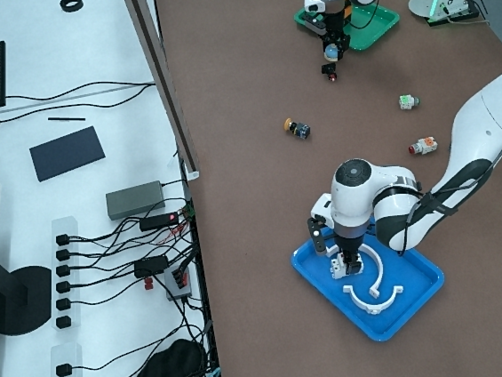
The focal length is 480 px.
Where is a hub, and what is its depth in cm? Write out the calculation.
Location: (177, 291)
Endpoints: (175, 265), (179, 298)
Apparent size = √((179 − 175)² + (298 − 265)²) = 33 px
Real size ≈ 9.2 cm
Distance = focal length × real size ÷ apparent size = 480 × 9.2 ÷ 33 = 133.8 cm
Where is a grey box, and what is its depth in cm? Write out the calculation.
Location: (136, 200)
Endpoints: (107, 207), (163, 193)
Apparent size = √((163 − 107)² + (207 − 193)²) = 58 px
Real size ≈ 16.2 cm
Distance = focal length × real size ÷ apparent size = 480 × 16.2 ÷ 58 = 134.1 cm
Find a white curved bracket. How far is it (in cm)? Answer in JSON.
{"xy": [381, 307], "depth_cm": 118.3}
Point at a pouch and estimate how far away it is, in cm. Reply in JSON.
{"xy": [189, 356], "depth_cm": 112.5}
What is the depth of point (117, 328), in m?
1.215
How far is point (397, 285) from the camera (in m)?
1.240
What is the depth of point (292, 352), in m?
1.161
